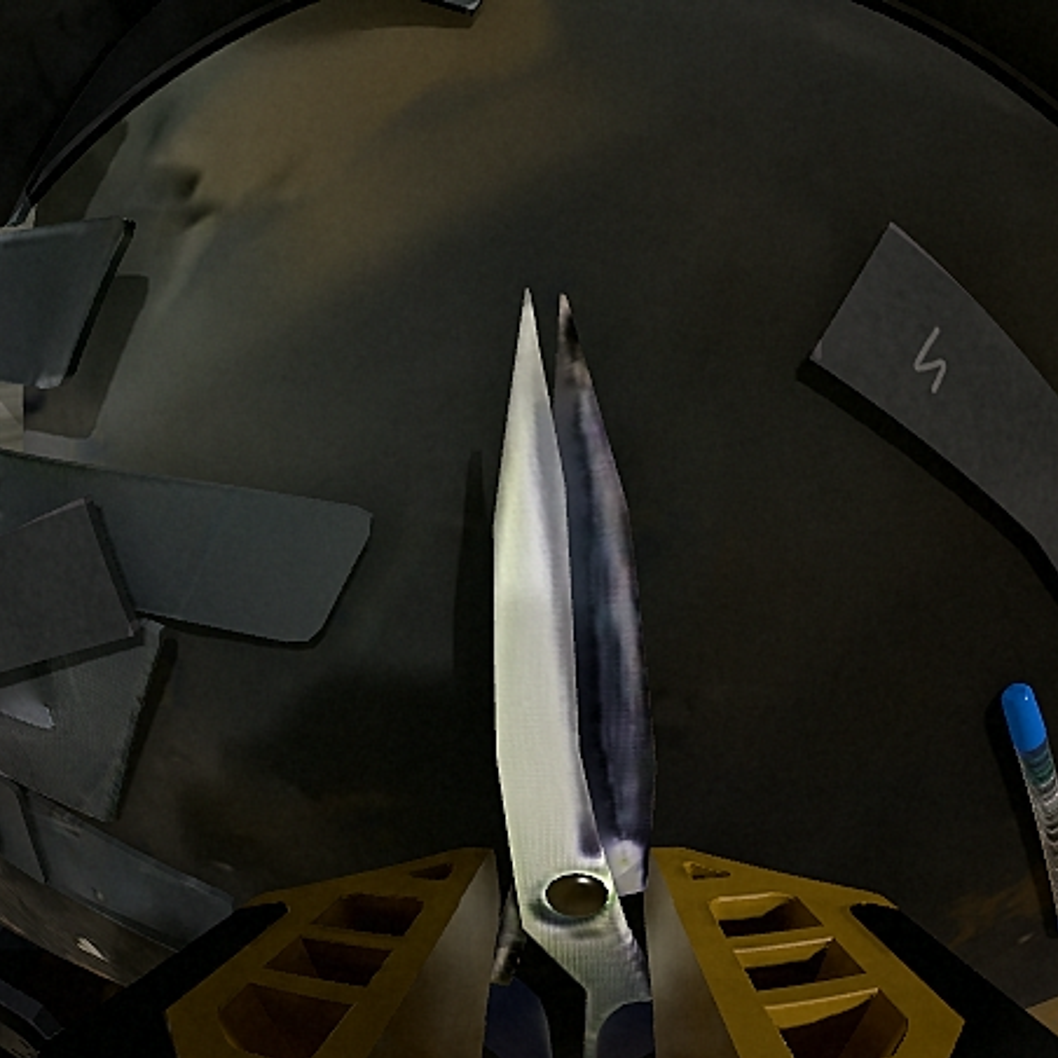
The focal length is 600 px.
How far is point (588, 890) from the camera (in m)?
0.079
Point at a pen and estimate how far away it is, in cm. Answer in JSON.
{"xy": [1042, 801], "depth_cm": 10.0}
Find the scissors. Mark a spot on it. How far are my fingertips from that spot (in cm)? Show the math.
Where the fingertips would meet: pixel (571, 875), depth ≈ 8.8 cm
Scissors: pixel (562, 516), depth ≈ 6.5 cm
Forward = object depth - fingertip depth = 6.5 - 8.8 = -2.3 cm
Right of the fingertips ≈ -0.2 cm
Down from the fingertips ≈ -5.3 cm
Distance = √(forward² + right² + down²) = √((-2.3)² + (-0.2)² + (-5.3)²) = 5.8 cm
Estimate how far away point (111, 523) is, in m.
0.086
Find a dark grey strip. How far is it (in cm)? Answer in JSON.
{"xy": [951, 408], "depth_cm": 7.8}
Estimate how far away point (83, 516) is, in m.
0.080
